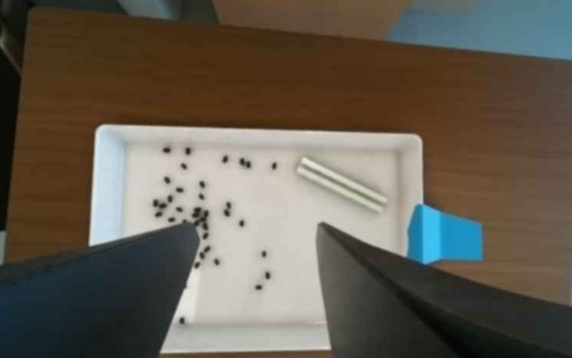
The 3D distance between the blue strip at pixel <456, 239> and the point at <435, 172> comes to 3.8 inches.
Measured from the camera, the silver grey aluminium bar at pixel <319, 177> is 12.7 inches away.
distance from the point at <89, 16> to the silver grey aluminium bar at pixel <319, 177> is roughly 14.7 inches
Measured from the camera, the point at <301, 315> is 13.1 inches away.
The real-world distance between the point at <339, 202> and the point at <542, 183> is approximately 11.8 inches.
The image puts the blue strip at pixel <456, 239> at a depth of 13.8 inches.
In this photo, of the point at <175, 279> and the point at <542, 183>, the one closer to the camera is the point at <175, 279>.
